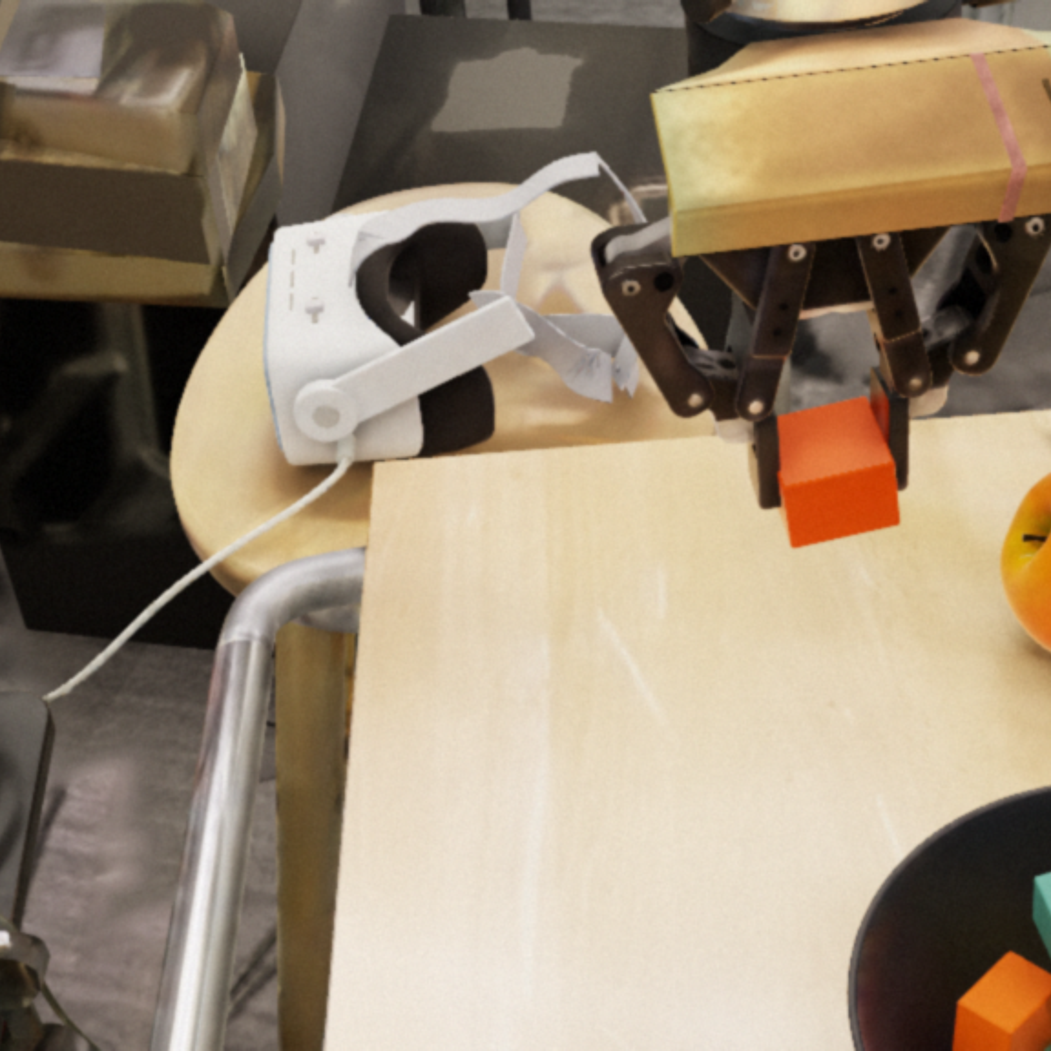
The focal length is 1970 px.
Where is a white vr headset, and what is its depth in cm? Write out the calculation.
Pixel: (351, 340)
Edge pixels: (428, 199), (488, 439)
Size in the image = √((488 − 428)² + (439 − 199)²) = 247 px
True size ≈ 13.1 cm
Distance from the camera = focal length × true size ÷ size in the image = 1970 × 13.1 ÷ 247 = 104.5 cm
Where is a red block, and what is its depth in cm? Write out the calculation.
Pixel: (831, 468)
Edge pixels: (818, 407), (847, 536)
Size in the image = √((847 − 818)² + (536 − 407)²) = 132 px
True size ≈ 4.4 cm
Distance from the camera = focal length × true size ÷ size in the image = 1970 × 4.4 ÷ 132 = 65.7 cm
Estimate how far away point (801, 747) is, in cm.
70.5
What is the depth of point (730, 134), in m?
0.472
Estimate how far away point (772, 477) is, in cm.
62.8
